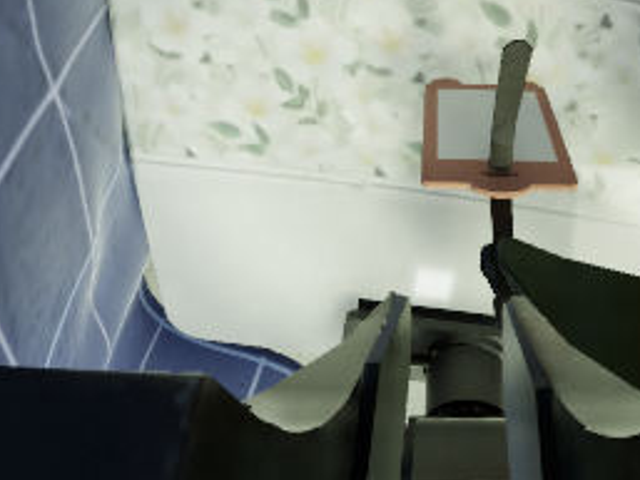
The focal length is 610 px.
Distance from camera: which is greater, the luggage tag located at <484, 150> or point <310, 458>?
the luggage tag located at <484, 150>
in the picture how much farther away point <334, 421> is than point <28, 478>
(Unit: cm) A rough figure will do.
about 4 cm
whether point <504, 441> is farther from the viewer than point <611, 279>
yes
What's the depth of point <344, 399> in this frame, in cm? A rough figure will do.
about 8 cm
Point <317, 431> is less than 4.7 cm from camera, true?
no
